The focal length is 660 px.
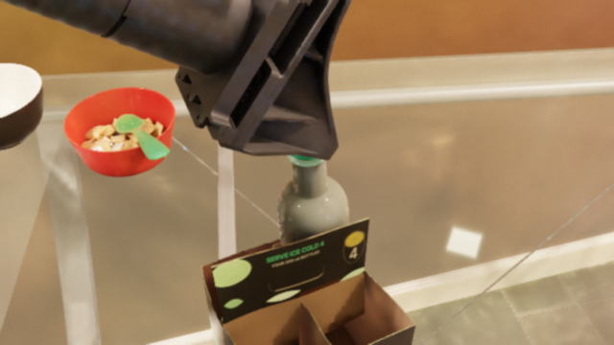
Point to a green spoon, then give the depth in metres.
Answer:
(153,144), 0.671 metres

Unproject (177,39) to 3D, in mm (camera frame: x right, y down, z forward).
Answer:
(-58, -60, 299)

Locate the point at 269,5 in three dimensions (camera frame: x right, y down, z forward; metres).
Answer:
(-0.017, -0.076, 0.300)

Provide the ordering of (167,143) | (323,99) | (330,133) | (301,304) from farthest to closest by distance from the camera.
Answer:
(167,143) → (301,304) → (330,133) → (323,99)

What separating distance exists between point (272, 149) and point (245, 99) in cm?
4.2

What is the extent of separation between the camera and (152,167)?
2.364 ft

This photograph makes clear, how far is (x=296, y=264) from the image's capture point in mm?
431

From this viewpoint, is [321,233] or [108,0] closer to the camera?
[108,0]

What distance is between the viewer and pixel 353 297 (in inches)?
19.15

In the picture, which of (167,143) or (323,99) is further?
(167,143)

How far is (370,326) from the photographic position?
506mm

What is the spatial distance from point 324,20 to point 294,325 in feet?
0.801

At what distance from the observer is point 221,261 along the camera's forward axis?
18.99 inches

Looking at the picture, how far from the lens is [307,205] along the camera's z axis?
425 mm

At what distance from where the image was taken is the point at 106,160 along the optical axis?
68.8 centimetres

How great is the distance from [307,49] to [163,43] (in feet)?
0.233

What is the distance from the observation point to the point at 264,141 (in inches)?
14.35

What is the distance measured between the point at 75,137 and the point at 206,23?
0.479 meters

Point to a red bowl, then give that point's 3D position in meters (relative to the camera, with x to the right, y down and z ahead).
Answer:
[113, 104], at (-0.224, -0.078, 0.768)
